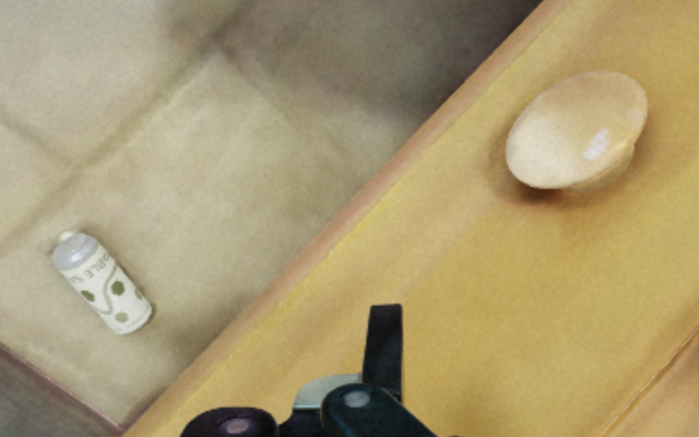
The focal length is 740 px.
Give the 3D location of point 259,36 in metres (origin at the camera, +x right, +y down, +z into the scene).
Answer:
(-0.076, -0.157, 0.662)

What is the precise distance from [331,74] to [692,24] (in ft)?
1.609

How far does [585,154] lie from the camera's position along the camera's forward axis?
20.1cm

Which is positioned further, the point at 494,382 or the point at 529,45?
the point at 529,45

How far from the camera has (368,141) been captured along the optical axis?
744 millimetres

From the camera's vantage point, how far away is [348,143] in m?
0.735

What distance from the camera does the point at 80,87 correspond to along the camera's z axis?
2.037 feet

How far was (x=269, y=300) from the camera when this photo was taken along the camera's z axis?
29.1 cm

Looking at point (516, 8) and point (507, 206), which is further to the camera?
point (516, 8)

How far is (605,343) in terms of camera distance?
0.183 m

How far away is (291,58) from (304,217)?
0.157 metres

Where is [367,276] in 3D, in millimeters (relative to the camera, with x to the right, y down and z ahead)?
(6, 20, 257)

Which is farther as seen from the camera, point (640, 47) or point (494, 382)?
point (640, 47)

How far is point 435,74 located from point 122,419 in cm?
46.1

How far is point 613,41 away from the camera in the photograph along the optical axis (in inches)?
9.93

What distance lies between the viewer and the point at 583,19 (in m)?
0.270

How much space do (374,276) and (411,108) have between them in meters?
0.515

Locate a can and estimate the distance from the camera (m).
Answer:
(98, 276), 0.644 m
